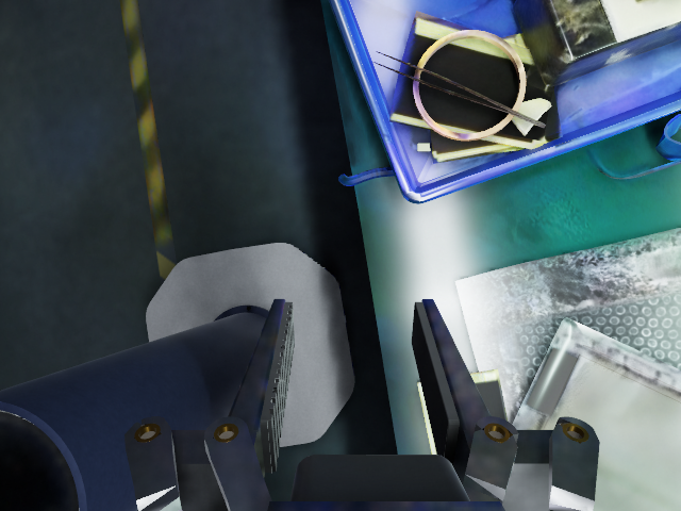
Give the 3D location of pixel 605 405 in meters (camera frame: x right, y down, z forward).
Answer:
(0.210, 0.118, 0.363)

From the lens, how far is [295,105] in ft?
3.827

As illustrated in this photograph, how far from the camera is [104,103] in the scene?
47.74 inches

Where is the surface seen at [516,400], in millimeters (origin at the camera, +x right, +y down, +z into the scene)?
(143, 118, 373)

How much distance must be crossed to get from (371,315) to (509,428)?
3.368 feet

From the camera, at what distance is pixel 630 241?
0.369 meters

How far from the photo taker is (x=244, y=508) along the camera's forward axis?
95mm

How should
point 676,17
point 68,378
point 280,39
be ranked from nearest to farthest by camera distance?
point 676,17 < point 68,378 < point 280,39

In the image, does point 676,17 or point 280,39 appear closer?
point 676,17

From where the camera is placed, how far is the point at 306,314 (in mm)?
1111

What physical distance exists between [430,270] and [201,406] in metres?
0.390

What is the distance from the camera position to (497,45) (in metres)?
0.356

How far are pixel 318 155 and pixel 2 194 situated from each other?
2.821 ft

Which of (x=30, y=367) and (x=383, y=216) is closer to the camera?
(x=383, y=216)

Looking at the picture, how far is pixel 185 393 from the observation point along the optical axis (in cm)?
57.9

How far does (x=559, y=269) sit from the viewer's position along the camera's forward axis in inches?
14.69

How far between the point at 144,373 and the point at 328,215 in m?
0.687
